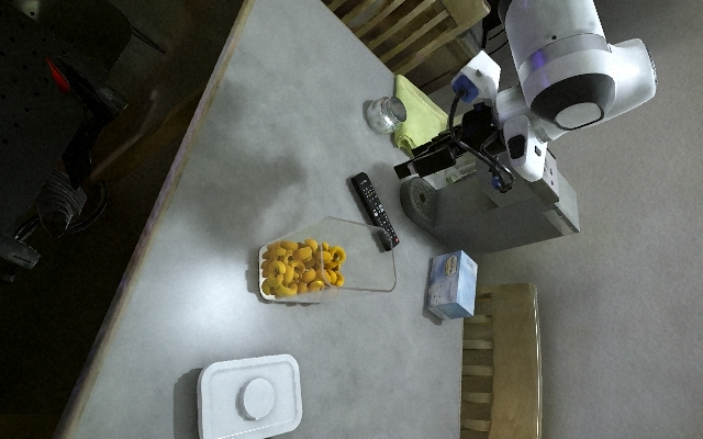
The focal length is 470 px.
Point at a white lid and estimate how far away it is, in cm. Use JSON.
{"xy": [243, 412], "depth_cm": 62.0}
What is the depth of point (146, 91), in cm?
152.9
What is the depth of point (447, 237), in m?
1.11
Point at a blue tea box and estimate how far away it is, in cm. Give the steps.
Position in the image: (461, 278)
Edge pixels: (449, 319), (454, 252)
Size in pixels = sqrt((454 - 449)^2 + (319 - 252)^2) = 67 px
Physical size ≈ 14.7 cm
Distance from the camera = focal length * physical size / size in pixels = 470 * 14.7 / 67 = 103.1 cm
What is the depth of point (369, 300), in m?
0.91
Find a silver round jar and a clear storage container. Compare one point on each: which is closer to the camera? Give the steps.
Silver round jar: pixel (377, 123), depth ≈ 104.7 cm
Clear storage container: pixel (280, 265), depth ≈ 69.2 cm
Compare the depths: 69.2 < 104.7
Closer: clear storage container
